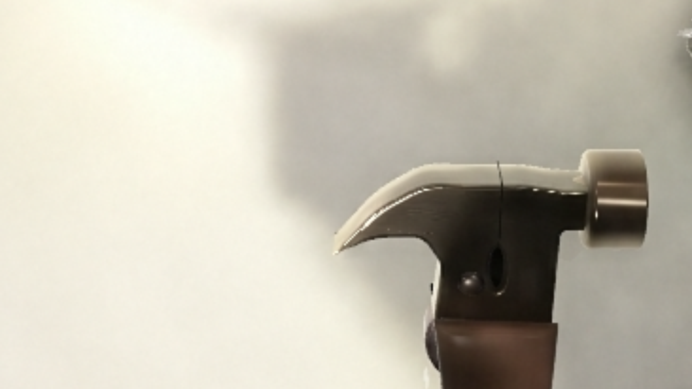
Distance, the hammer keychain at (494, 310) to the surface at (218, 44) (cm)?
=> Around 8.1cm.
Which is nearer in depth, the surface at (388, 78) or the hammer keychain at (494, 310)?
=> The hammer keychain at (494, 310) is closest.
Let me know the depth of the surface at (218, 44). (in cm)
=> Estimated at 20.3cm.
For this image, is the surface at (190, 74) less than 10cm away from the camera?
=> No.
